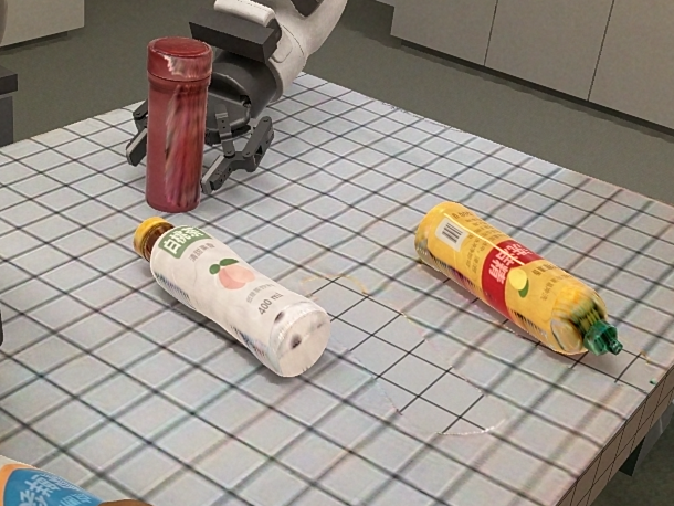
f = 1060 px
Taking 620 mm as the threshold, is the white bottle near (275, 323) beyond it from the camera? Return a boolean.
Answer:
true
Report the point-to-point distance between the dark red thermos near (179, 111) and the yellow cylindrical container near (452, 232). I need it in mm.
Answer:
about 287 mm
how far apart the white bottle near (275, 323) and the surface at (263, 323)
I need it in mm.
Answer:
about 11 mm
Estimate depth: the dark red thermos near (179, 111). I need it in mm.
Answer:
about 1019 mm
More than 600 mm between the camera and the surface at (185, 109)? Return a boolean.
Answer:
true
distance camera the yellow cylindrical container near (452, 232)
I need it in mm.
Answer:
about 997 mm
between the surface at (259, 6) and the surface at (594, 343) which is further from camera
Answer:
the surface at (259, 6)
